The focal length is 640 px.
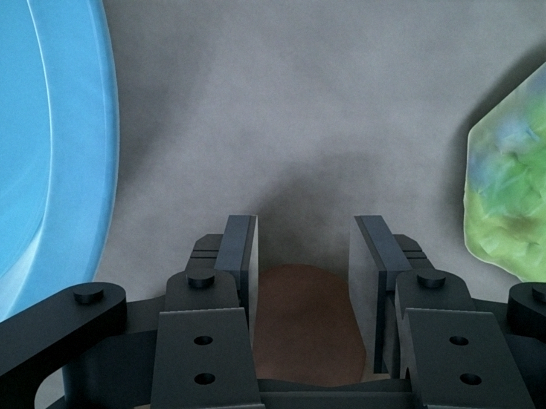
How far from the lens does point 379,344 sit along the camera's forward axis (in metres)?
0.125

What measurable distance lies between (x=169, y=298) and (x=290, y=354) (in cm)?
7.5

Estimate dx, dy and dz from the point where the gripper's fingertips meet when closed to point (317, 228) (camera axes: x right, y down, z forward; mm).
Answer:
(10, -4, 103)

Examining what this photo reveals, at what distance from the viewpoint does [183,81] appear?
0.236 m

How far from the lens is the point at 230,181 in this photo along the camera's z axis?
0.818 feet

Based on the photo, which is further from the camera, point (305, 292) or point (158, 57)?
point (158, 57)

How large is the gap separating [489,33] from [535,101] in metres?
0.037

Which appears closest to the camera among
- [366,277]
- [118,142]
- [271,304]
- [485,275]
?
[366,277]

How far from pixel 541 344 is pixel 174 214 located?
0.173 meters

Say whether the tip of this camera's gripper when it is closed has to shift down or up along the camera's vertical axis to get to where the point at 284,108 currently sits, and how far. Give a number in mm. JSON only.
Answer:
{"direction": "up", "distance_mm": 50}

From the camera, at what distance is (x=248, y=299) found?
12.2cm

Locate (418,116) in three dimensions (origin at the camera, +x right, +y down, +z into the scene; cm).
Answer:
(5.4, -3.3, 23.9)

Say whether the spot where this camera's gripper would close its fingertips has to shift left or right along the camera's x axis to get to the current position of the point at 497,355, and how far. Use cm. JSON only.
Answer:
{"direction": "right", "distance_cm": 2.0}

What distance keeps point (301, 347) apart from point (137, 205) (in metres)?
0.108

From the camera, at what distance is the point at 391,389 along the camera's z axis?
8.5cm

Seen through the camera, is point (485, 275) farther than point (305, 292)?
Yes

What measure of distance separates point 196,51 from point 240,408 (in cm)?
18.5

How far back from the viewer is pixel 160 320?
0.088 metres

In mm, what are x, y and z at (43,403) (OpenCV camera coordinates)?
(-103, 89, 288)

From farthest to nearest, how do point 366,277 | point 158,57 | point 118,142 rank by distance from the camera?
1. point 158,57
2. point 118,142
3. point 366,277

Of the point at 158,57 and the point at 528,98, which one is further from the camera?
the point at 158,57

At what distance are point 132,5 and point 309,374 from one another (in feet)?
0.466

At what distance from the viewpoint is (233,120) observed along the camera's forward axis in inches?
9.48

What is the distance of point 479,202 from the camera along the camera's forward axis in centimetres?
22.0

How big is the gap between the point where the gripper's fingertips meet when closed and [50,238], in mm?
64

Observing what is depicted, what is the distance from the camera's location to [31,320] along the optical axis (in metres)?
0.099

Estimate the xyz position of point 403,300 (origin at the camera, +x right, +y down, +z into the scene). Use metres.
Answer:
(0.022, 0.016, 0.106)
